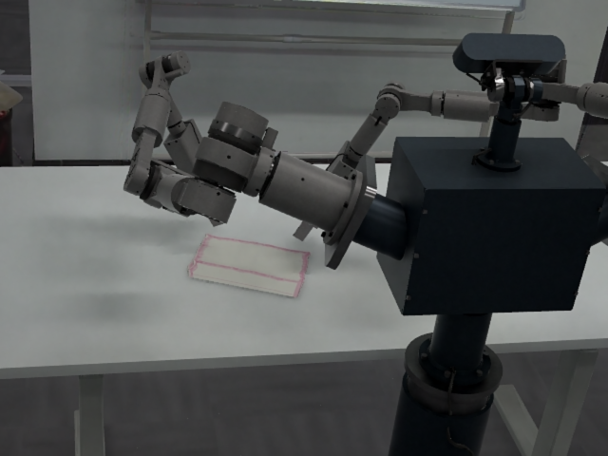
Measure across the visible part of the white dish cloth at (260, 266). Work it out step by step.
Physical size ≈ 22.8 cm
Opposite edges: (195, 254), (304, 275)
Apparent size = √((304 − 195)² + (275 − 254)²) = 111 px
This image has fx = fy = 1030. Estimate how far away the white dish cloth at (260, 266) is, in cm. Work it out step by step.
Distance from the camera = focal length × physical size / apparent size = 1030 × 22.8 / 111 = 211.6 cm
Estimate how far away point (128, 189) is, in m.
1.79
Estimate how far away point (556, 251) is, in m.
1.51
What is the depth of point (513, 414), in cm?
287.4
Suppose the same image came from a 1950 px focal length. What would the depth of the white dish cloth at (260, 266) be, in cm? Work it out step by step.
Distance from the camera = focal length × physical size / apparent size = 1950 × 22.8 / 111 = 400.5 cm
